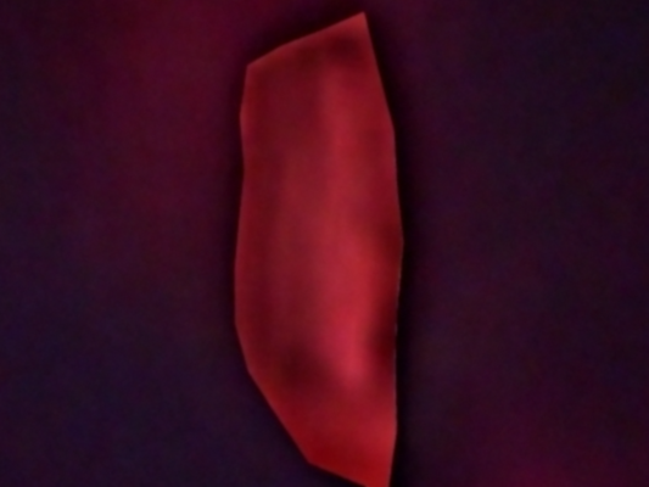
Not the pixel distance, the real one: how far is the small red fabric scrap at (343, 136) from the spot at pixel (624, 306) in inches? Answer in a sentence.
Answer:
A string stretched from the small red fabric scrap at (343, 136) to the spot at pixel (624, 306) would measure 1.3 inches.
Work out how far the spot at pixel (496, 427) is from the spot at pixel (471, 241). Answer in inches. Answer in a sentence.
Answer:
From the spot at pixel (496, 427) to the spot at pixel (471, 241) it is 0.7 inches.
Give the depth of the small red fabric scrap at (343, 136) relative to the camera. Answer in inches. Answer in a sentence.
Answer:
The picture puts the small red fabric scrap at (343, 136) at a depth of 6.4 inches.
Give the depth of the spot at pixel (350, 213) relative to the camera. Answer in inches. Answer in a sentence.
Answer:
Measured from the camera, the spot at pixel (350, 213) is 6.4 inches away.
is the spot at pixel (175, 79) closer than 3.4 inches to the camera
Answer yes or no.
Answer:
no
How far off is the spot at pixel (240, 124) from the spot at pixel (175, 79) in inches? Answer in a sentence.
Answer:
In the real scene, the spot at pixel (175, 79) and the spot at pixel (240, 124) are separated by 0.3 inches, point to point.
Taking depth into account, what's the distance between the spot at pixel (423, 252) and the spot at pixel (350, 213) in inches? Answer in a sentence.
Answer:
Between the spot at pixel (423, 252) and the spot at pixel (350, 213), the distance is 0.3 inches.
